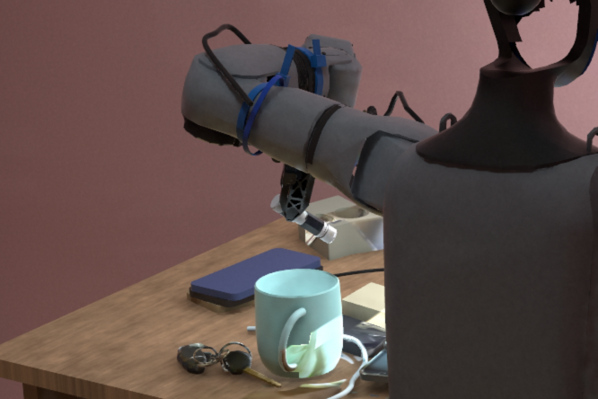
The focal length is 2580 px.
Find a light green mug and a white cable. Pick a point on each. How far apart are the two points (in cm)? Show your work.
Light green mug: at (285, 321), depth ≈ 251.5 cm
White cable: at (364, 351), depth ≈ 257.1 cm
Difference across the image ≈ 8.6 cm
Depth difference = 257.1 − 251.5 = 5.6 cm
Total distance = √(difference across the image² + depth difference²) = √(8.6² + 5.6²) = 10.3 cm
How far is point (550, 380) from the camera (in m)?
1.99
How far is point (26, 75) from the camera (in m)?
3.50
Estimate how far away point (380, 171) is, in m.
2.13
